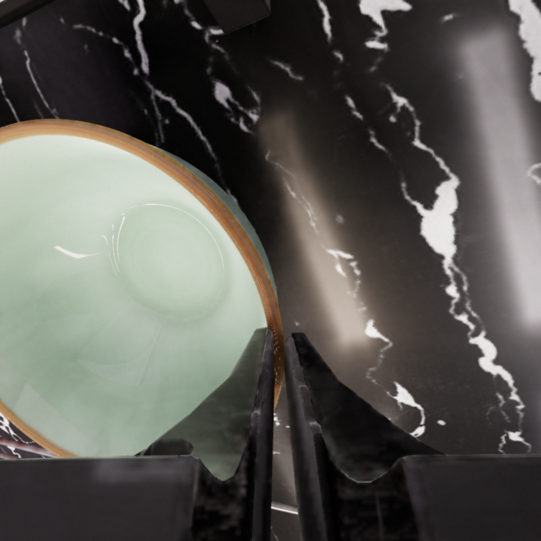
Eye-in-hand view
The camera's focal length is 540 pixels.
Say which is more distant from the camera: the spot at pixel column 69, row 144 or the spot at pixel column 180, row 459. The spot at pixel column 69, row 144.
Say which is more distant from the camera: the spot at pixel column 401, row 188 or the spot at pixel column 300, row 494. The spot at pixel column 401, row 188.
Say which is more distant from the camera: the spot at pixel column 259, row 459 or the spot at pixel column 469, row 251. The spot at pixel column 469, row 251.
